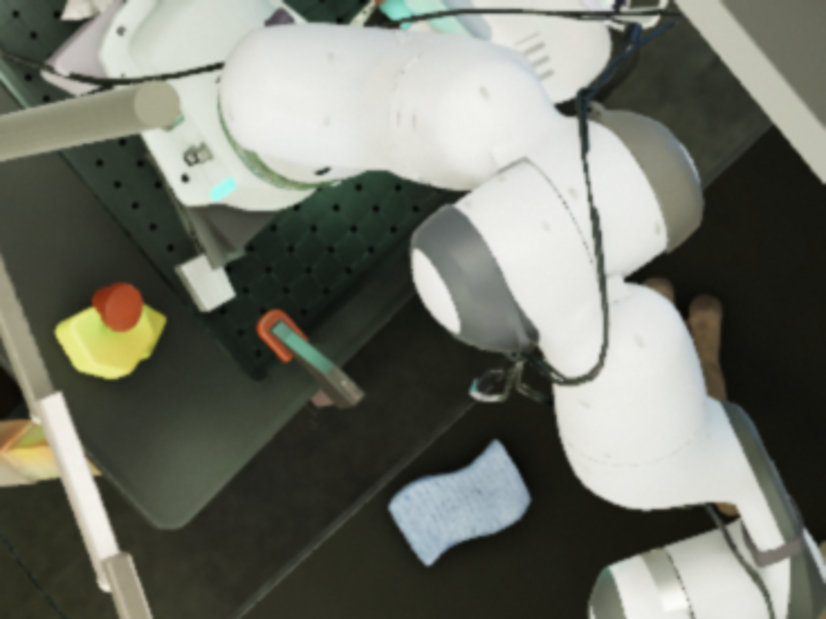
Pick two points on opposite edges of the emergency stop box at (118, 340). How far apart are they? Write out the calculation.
Actual size ≈ 6.2 cm
Edge pixels: (89, 307), (138, 363)
Apparent size = √((138 - 89)² + (363 - 307)²) = 74 px
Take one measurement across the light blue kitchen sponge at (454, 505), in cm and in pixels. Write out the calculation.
Actual size ≈ 11.8 cm
Edge pixels: (402, 533), (519, 473)
Apparent size = √((519 - 402)² + (533 - 473)²) = 131 px
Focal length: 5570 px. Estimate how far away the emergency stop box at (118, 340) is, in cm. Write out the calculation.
Depth = focal length × actual size / apparent size = 5570 × 6.2 / 74 = 466.7 cm
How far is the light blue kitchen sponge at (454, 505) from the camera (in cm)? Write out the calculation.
Depth = focal length × actual size / apparent size = 5570 × 11.8 / 131 = 501.7 cm
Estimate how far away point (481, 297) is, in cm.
398.2
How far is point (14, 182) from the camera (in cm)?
465.3
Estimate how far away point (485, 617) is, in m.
4.895
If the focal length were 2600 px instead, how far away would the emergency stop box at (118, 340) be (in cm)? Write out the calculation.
Depth = focal length × actual size / apparent size = 2600 × 6.2 / 74 = 217.8 cm
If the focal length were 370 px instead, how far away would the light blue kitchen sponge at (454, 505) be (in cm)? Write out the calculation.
Depth = focal length × actual size / apparent size = 370 × 11.8 / 131 = 33.3 cm
